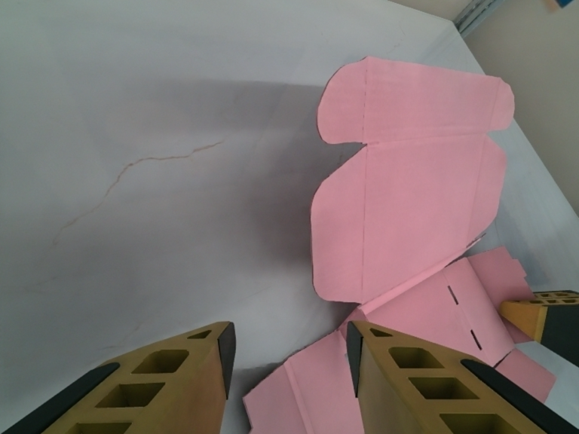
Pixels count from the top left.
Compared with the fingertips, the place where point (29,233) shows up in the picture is higher.
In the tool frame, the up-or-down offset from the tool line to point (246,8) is 8 inches up.
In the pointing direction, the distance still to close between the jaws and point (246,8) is 11 inches.
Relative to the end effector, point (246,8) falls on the left.
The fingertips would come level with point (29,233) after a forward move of 2 inches.
